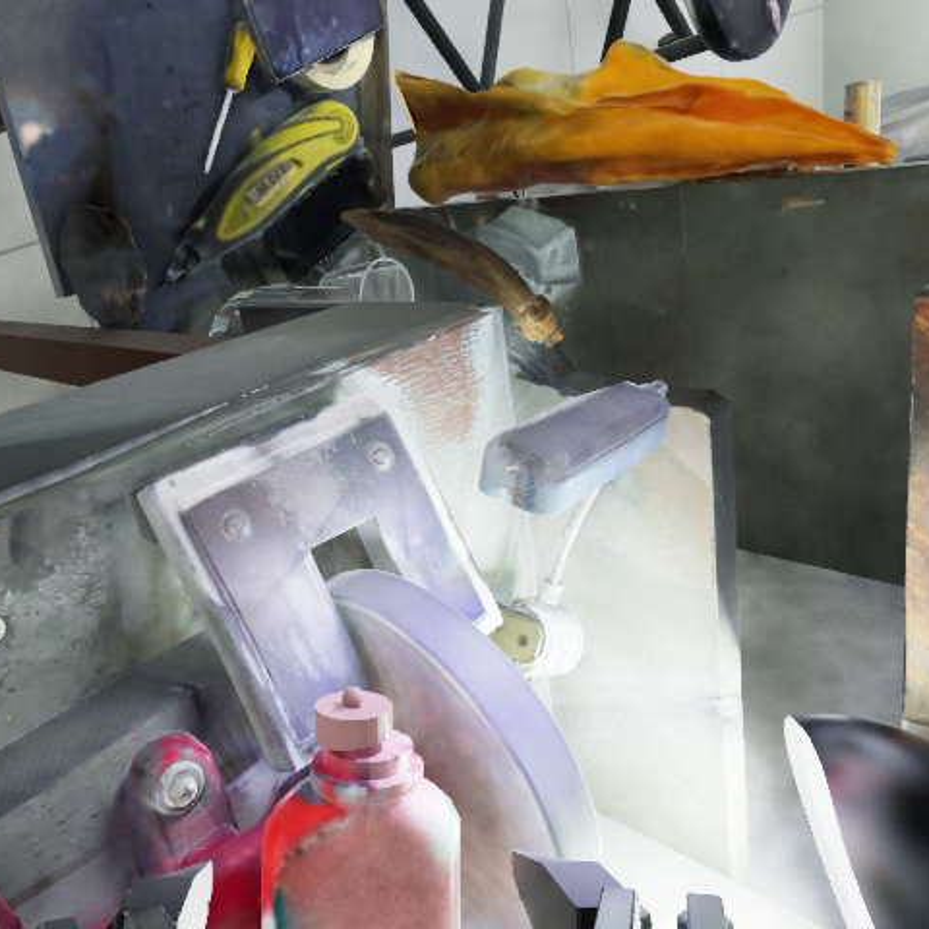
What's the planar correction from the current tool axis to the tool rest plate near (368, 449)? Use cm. 0.8 cm to the right, then 12.0 cm up.
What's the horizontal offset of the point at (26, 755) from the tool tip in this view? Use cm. 10.1 cm to the left.
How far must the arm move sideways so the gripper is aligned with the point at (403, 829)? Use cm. 1.3 cm to the right.
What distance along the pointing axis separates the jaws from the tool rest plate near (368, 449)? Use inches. Around 3.0 in.
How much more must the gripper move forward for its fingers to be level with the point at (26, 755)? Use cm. Around 5.3 cm.
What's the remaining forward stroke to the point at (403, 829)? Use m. Around 0.014 m.
